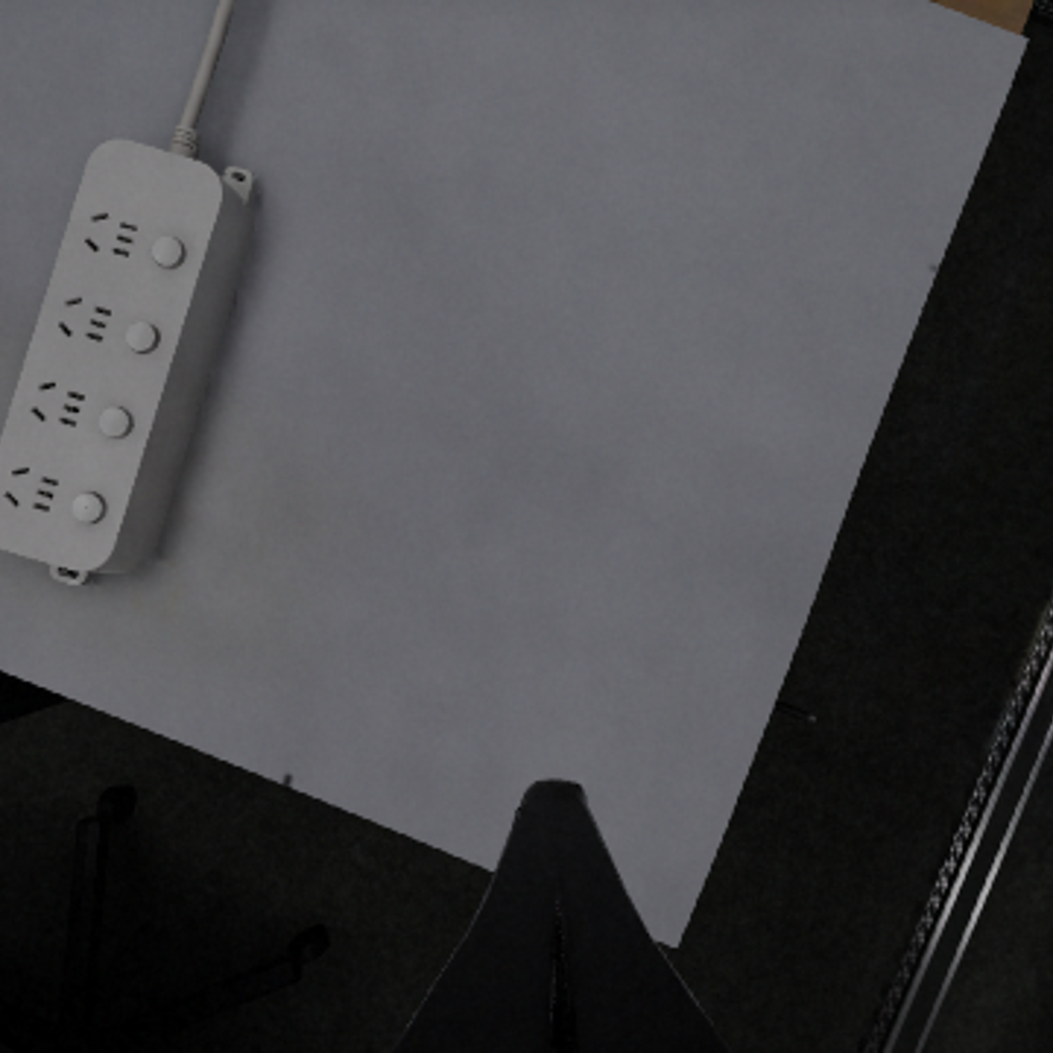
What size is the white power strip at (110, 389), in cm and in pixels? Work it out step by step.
Physical size: about 22.5 cm
Opposite edges: (52, 576), (192, 128)
Apparent size = sqrt((192 - 52)^2 + (576 - 128)^2) = 469 px
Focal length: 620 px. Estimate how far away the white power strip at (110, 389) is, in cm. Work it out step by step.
Distance from the camera = focal length * physical size / apparent size = 620 * 22.5 / 469 = 29.7 cm
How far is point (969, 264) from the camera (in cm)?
98.7
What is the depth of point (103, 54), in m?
0.33
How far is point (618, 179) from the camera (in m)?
0.33
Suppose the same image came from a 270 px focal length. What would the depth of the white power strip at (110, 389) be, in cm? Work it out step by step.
Distance from the camera = focal length * physical size / apparent size = 270 * 22.5 / 469 = 13.0 cm
